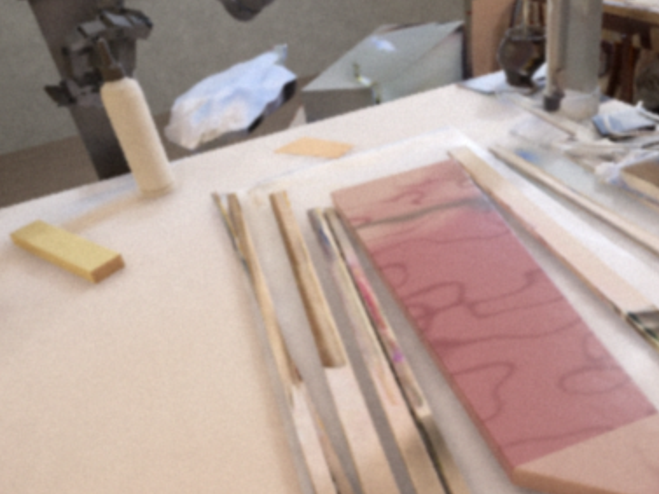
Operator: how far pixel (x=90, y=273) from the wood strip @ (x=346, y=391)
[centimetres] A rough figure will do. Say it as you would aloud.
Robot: Forty-three centimetres
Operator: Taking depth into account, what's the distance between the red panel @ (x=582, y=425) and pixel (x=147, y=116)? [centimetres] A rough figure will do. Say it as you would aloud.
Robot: Seventy-six centimetres
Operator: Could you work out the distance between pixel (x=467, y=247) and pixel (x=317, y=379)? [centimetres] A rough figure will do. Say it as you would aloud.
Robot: Twenty-one centimetres
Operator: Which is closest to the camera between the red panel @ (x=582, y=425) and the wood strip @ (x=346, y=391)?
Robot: The red panel
